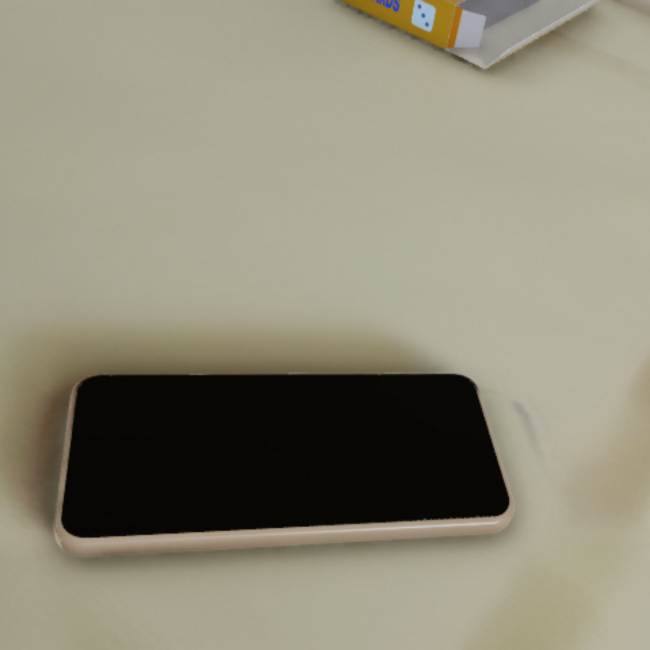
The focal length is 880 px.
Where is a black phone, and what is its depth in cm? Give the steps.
Position in the image: (149, 465)
Edge pixels: (60, 465), (502, 463)
Size in the image = sqrt((502 - 60)**2 + (465 - 463)**2) = 442 px
Real size ~ 16.5 cm
Depth = focal length * real size / size in the image = 880 * 16.5 / 442 = 32.9 cm
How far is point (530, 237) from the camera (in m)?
0.50
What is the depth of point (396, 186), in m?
0.51
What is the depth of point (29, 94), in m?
0.50
